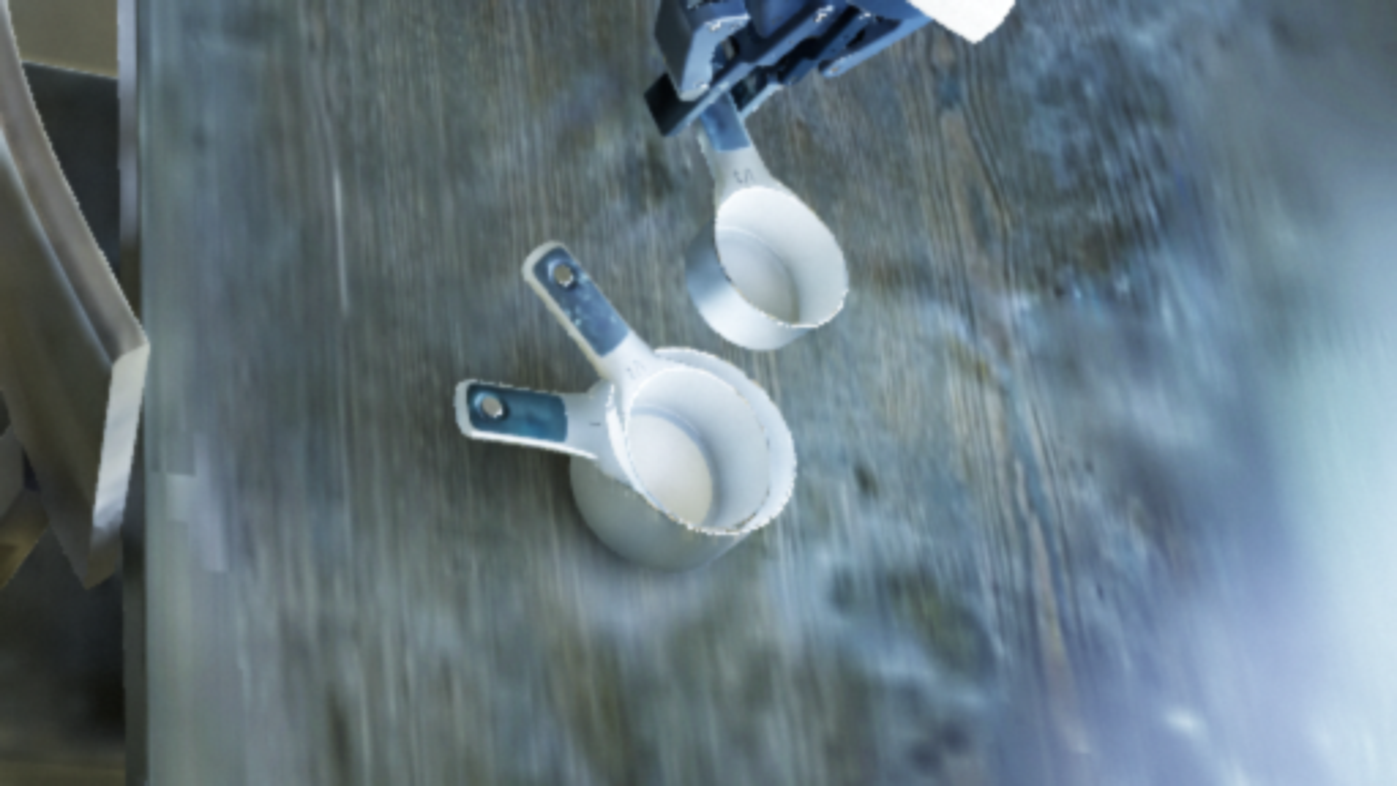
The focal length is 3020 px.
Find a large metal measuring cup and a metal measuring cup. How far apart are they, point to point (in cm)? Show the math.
Large metal measuring cup: pixel (626, 508), depth ≈ 121.8 cm
Metal measuring cup: pixel (768, 293), depth ≈ 124.2 cm
Difference in the image plane ≈ 10.5 cm
Depth difference = 124.2 - 121.8 = 2.4 cm
Distance = √(difference in the image plane² + depth difference²) = √(10.5² + 2.4²) = 10.8 cm
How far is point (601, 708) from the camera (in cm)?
120.4
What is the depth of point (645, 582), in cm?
124.4
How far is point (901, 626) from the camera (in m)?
1.29
